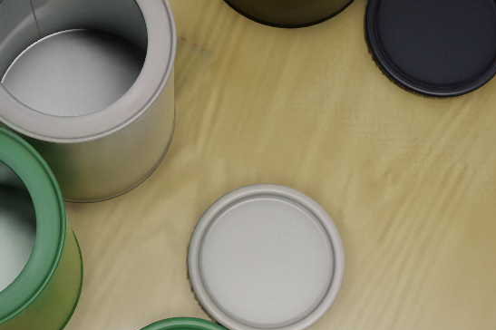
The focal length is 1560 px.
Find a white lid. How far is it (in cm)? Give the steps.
Location: (279, 249)
Opposite edges: (187, 261), (344, 261)
Apparent size = 344 − 187 = 157 px
Actual size ≈ 8.7 cm
Depth = focal length × actual size / apparent size = 1560 × 8.7 / 157 = 86.4 cm
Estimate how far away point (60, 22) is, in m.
0.868
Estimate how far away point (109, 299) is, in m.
0.858
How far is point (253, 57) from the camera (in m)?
0.892
